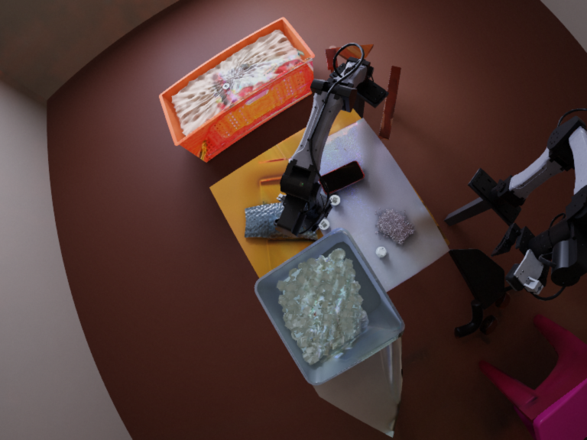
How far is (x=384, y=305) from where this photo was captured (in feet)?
2.715

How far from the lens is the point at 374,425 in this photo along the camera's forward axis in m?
0.789

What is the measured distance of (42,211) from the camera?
1585 millimetres

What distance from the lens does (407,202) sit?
894 millimetres

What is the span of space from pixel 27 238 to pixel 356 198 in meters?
1.916

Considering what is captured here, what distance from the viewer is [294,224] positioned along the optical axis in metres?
0.686

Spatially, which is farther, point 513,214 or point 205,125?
point 205,125

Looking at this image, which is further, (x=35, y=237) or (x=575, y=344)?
(x=35, y=237)

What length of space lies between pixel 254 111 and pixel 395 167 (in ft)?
2.594

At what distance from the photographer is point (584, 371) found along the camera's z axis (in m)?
0.673

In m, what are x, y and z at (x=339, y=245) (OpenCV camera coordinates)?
(0.139, 0.077, 0.896)

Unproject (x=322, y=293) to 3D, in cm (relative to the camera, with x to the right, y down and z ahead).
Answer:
(8.0, 20.1, 80.6)

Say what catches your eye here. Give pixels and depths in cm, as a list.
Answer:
- tub [305,289]: 80.7 cm
- white mat [374,195]: 91.3 cm
- black red rounded slab [338,179]: 92.2 cm
- orange crate [276,59]: 129.8 cm

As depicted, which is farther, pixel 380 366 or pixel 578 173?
pixel 380 366

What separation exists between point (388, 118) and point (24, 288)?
2080 millimetres

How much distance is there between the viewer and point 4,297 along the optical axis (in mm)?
1040

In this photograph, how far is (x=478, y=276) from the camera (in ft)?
3.810

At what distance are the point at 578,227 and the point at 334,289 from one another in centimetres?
60.5
